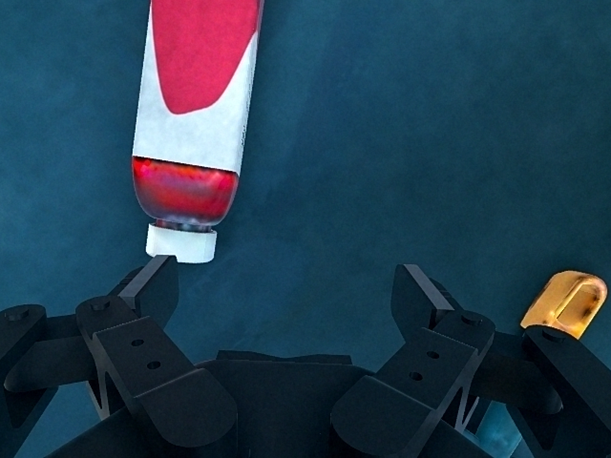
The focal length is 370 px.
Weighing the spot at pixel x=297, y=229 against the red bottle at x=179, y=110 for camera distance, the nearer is the red bottle at x=179, y=110.
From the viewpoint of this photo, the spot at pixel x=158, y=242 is nineteen centimetres away.
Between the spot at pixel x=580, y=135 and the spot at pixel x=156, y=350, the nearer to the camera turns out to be the spot at pixel x=156, y=350.
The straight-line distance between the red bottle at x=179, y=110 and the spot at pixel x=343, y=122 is eleven centimetres.
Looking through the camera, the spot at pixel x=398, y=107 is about twenty-five centimetres away.
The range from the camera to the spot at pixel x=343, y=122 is twenty-five centimetres.
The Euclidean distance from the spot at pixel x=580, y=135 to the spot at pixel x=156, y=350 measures thirty-one centimetres.
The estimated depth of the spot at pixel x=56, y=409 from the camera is twenty-four centimetres.
